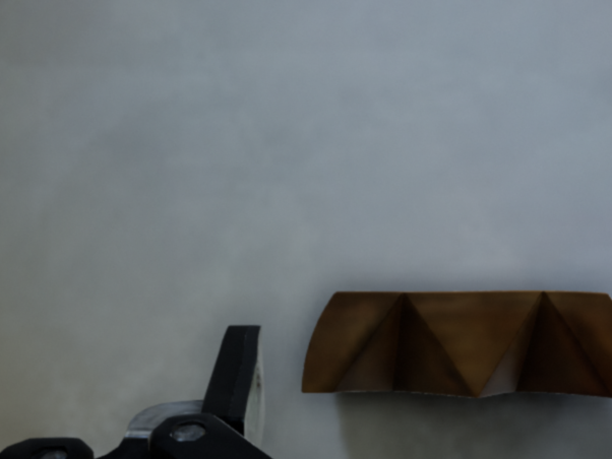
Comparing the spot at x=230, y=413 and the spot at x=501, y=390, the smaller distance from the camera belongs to the spot at x=230, y=413.
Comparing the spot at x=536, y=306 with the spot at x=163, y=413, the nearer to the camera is the spot at x=163, y=413.
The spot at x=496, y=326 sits sixteen centimetres from the camera.
